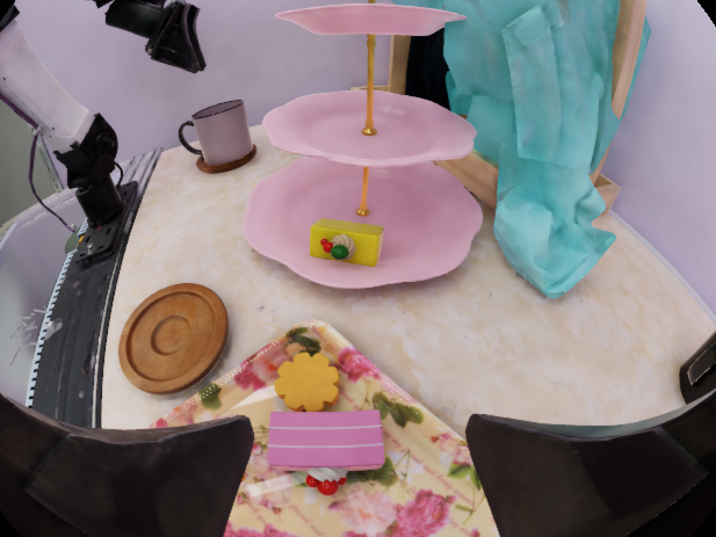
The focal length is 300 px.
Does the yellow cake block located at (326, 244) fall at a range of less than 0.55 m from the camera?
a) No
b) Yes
b
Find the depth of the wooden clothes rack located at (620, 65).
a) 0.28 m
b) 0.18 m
b
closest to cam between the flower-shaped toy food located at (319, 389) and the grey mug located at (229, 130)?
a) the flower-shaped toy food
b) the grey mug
a
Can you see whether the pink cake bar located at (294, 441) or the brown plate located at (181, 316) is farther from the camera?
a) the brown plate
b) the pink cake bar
a
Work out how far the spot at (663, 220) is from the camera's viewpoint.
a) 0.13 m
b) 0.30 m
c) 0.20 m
b
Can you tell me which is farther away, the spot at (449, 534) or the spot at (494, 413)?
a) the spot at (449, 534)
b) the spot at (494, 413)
b
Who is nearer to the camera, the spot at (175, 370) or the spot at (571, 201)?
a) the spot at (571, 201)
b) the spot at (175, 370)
b
